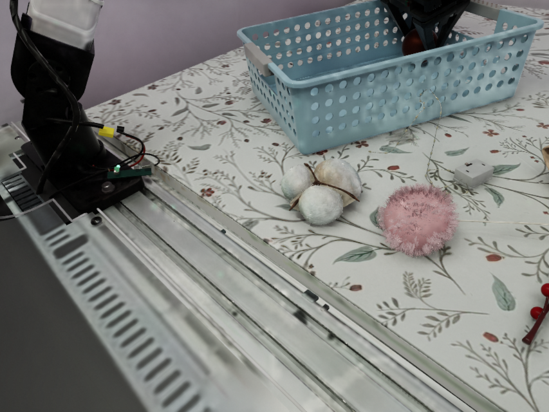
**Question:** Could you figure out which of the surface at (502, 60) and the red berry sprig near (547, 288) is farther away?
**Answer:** the surface at (502, 60)

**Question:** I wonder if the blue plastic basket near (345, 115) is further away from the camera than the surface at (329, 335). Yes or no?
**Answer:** yes

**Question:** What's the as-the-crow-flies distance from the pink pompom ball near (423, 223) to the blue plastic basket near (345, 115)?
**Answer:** 16.9 cm

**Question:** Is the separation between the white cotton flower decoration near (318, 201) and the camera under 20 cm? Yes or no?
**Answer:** no

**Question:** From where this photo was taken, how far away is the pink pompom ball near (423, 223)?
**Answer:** 29.4 cm

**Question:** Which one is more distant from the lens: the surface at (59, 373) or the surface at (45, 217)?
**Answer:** the surface at (45, 217)

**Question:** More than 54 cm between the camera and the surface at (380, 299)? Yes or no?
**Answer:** no

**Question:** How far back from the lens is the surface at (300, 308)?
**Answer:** 29.6 cm

